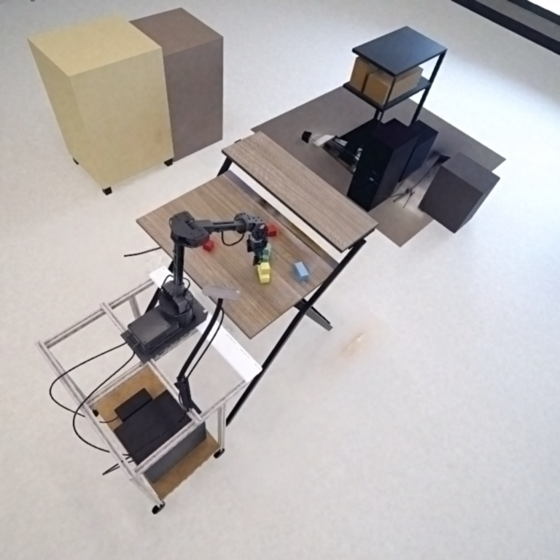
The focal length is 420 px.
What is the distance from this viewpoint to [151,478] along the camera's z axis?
1452 millimetres

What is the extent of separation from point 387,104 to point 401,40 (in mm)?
412

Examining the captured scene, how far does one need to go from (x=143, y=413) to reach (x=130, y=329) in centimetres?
34.0

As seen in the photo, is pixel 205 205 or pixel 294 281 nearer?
pixel 294 281

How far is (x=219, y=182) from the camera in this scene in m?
1.681

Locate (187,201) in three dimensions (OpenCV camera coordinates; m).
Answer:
(-0.357, -0.301, 1.602)

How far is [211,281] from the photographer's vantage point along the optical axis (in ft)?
4.634

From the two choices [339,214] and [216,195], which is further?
[216,195]

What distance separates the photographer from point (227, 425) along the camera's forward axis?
6.023 feet

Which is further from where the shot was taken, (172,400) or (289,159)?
(289,159)

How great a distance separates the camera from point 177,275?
114.2 cm

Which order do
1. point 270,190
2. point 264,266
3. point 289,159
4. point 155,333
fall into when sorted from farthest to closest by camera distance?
point 289,159, point 270,190, point 264,266, point 155,333

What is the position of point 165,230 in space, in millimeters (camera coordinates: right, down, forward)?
(-414, -181, 1512)

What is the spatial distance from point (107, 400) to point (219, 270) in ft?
2.469

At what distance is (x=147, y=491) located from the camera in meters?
1.308

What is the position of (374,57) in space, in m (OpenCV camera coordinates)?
(0.543, -1.276, 2.398)

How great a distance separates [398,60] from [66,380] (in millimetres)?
2363

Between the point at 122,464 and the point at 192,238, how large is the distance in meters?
0.615

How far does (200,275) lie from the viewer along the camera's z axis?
142.1 cm

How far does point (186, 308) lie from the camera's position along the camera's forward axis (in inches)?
48.38

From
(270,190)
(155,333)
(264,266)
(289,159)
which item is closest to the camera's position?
(155,333)

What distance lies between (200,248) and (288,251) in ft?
1.042

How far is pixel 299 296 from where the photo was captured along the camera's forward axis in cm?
142.0
